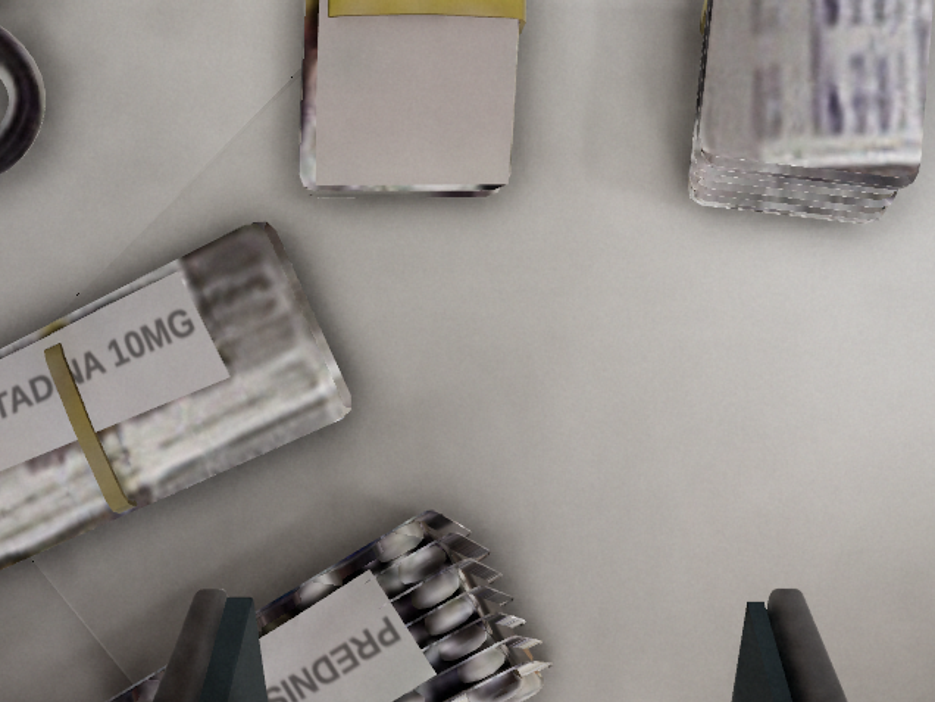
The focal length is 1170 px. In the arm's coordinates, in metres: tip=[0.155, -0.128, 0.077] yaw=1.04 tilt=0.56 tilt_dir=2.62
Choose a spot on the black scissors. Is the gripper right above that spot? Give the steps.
Black scissors: pixel (28, 115)
Where the gripper would land: (497, 524)
Offset right in the picture ≈ -0.097 m
Offset up in the picture ≈ 0.088 m
Picture right, in the arm's axes = (cos(yaw), sin(yaw)) = (cos(1.04), sin(1.04)) = (0.506, 0.862)
Picture up, in the arm's axes = (-sin(yaw), cos(yaw)) = (-0.862, 0.506)
Move = offset right * picture right + offset up * picture up = -0.097 * (0.506, 0.862) + 0.088 * (-0.862, 0.506) = (-0.125, -0.039) m
Target = tip + move = (0.155, -0.128) + (-0.125, -0.039) = (0.030, -0.167) m
Length of the move = sqrt((-0.125)^2 + (-0.039)^2) = 0.131 m
Lined up (within 0.02 m)? 0.131 >= 0.02, so no
